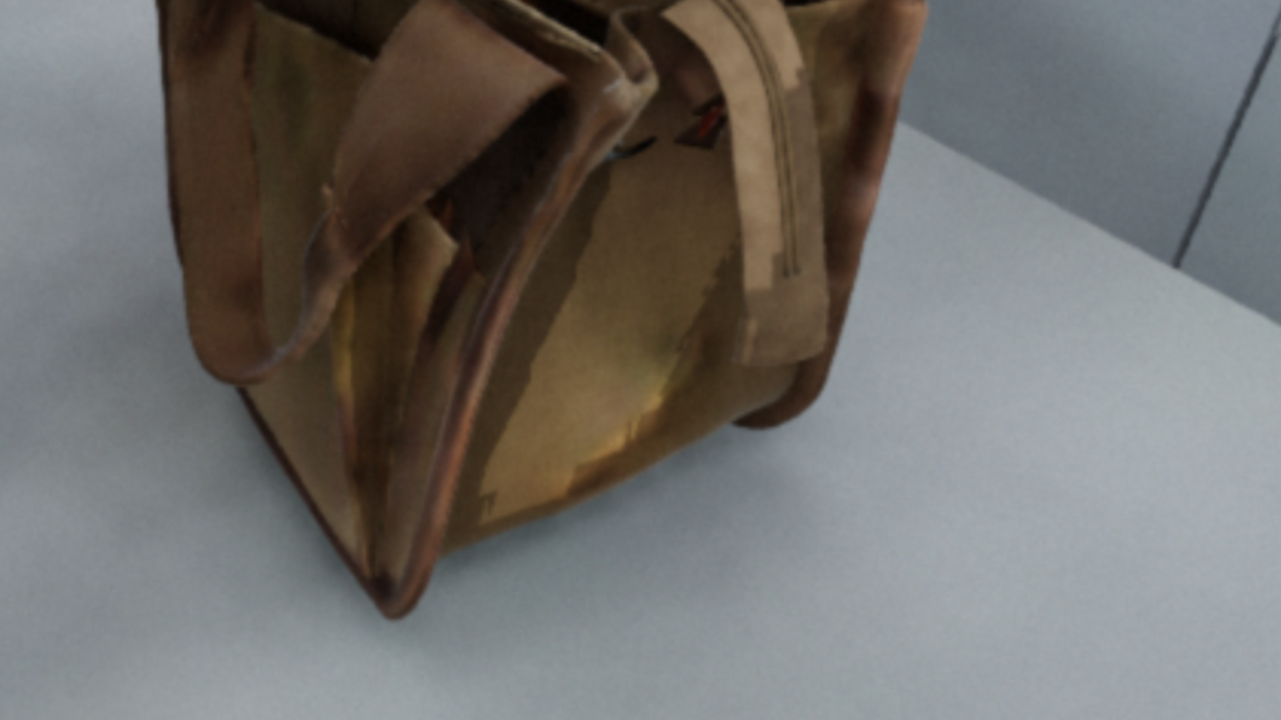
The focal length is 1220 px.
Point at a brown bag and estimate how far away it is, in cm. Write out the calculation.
Pixel: (635, 251)
Edge pixels: (168, 192), (899, 104)
Size in the image = √((899 - 168)² + (192 - 104)²) = 736 px
Real size ≈ 20.4 cm
Distance = focal length × real size / size in the image = 1220 × 20.4 / 736 = 33.8 cm
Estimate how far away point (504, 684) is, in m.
0.37
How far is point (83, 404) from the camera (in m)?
0.46
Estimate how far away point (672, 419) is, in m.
0.38
